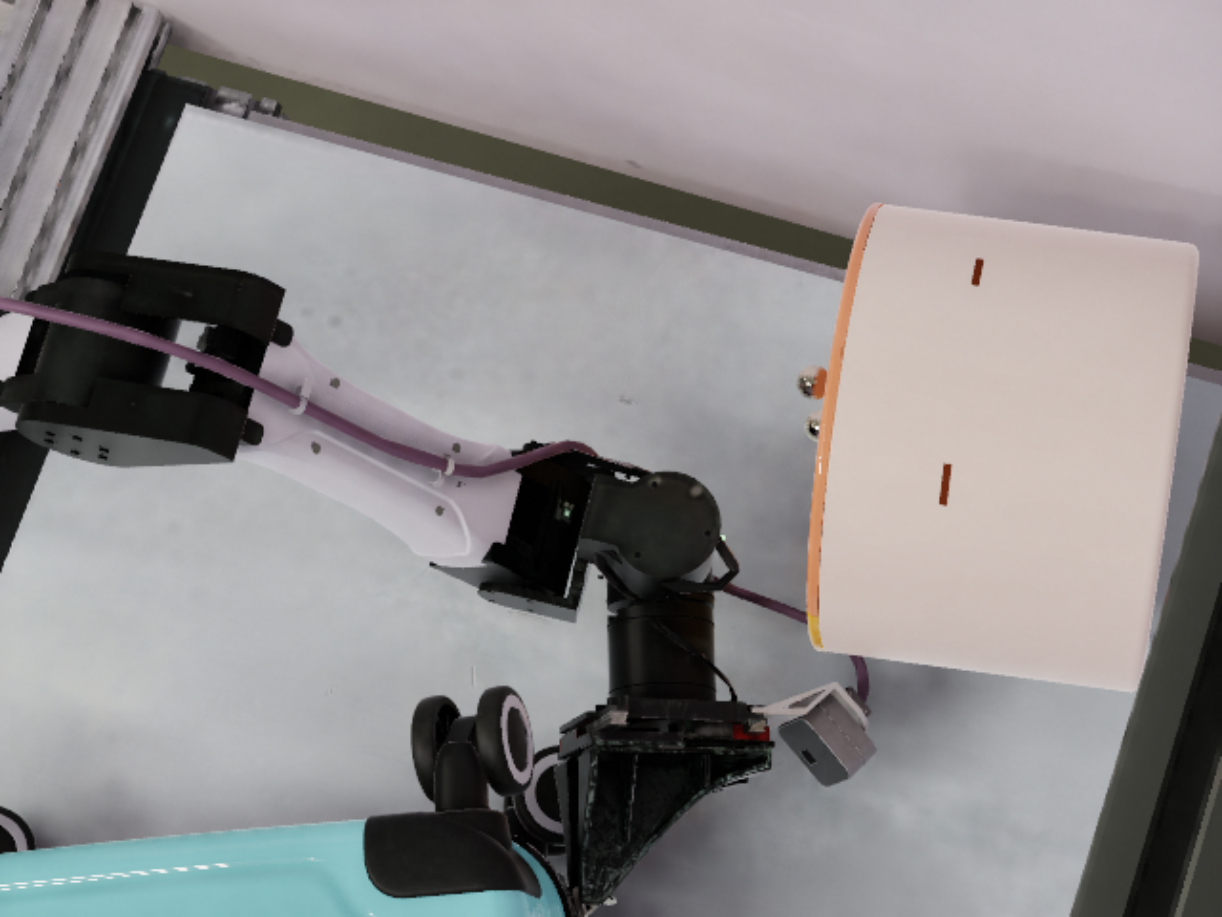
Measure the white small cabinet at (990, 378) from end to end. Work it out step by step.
Actual span: about 22.8 cm
Opposite edges: (952, 668), (1012, 221)
Span in pixels = sqrt((1012 - 952)^2 + (668 - 221)^2) = 451 px
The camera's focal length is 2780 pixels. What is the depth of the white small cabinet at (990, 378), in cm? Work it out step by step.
Depth = focal length * actual span / span in pixels = 2780 * 22.8 / 451 = 140.5 cm
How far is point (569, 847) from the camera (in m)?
1.45
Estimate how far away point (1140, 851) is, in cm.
54.2
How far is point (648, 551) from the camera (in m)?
1.40
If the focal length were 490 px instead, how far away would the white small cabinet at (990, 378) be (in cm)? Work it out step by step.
Depth = focal length * actual span / span in pixels = 490 * 22.8 / 451 = 24.8 cm
